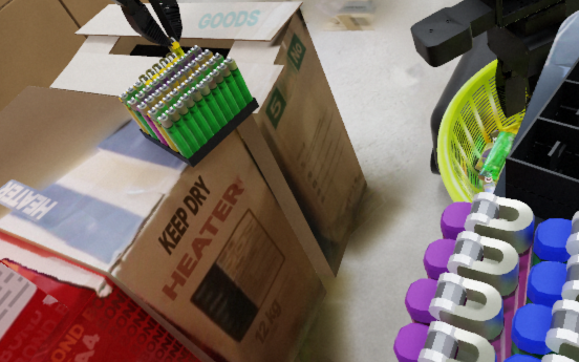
point (x=19, y=194) depth (from camera): 70.7 cm
point (x=211, y=6) depth (from camera): 91.2 cm
point (x=31, y=124) depth (from camera): 82.1 cm
point (x=513, y=228) depth (from camera): 11.7 cm
point (x=29, y=310) depth (from camera): 51.6 cm
point (x=115, y=84) depth (from camera): 86.7 cm
point (x=316, y=160) camera distance: 93.5 cm
estimated 3D distance, point (x=19, y=194) to point (x=31, y=124): 16.7 cm
